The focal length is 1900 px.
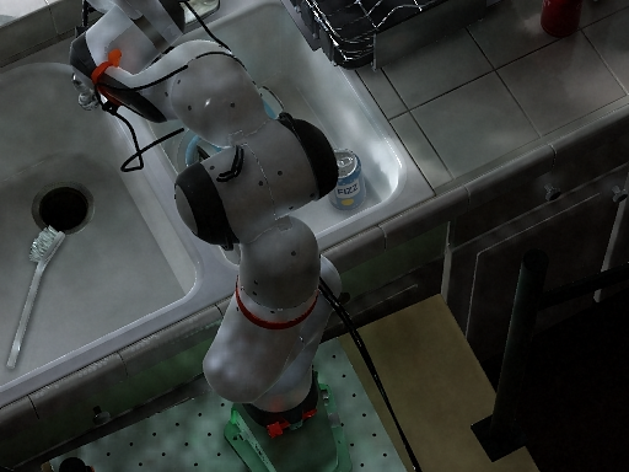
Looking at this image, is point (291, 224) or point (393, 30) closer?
point (291, 224)

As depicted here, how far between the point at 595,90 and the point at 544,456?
963mm

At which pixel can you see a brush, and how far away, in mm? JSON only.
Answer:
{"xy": [42, 248], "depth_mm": 3278}

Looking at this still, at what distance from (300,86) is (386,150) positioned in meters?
0.32

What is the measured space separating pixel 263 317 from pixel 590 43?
3.000 ft

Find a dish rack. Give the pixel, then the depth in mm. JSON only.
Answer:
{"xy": [397, 35], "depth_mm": 3081}

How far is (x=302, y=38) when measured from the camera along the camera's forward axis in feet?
10.70

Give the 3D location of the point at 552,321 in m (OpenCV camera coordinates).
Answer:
(0.475, 0.171, 3.792)

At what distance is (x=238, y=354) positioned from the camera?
2.65m

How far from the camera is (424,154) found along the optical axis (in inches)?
121.48

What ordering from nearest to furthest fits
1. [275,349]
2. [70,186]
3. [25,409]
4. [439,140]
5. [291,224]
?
[291,224], [275,349], [25,409], [439,140], [70,186]

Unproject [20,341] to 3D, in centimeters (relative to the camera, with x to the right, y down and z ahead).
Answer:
(-49.7, 17.7, 320.3)

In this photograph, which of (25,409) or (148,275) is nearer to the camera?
(25,409)

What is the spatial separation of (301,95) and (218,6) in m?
0.25

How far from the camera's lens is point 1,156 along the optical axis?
330.7cm

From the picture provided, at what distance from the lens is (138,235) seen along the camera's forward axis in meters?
3.31

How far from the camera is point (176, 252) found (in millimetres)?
3126

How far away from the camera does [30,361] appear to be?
10.495 feet

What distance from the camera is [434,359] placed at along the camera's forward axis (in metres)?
3.12
